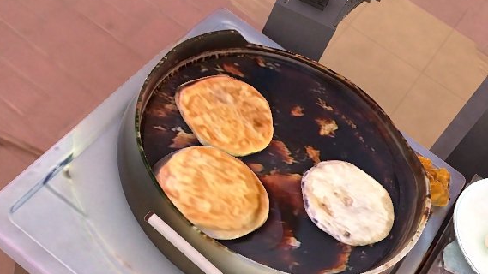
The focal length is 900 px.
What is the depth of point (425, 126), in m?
2.81
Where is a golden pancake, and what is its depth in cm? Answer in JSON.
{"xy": [217, 116], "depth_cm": 162.2}
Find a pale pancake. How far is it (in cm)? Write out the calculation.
Location: (340, 192)
Edge pixels: (303, 174), (389, 231)
Size in the image = sqrt((389 - 303)^2 + (231 - 174)^2) = 103 px
Real size ≈ 17.8 cm
Distance = focal length * real size / size in the image = 900 * 17.8 / 103 = 155.5 cm
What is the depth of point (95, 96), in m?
2.55
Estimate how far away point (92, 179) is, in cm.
152.6
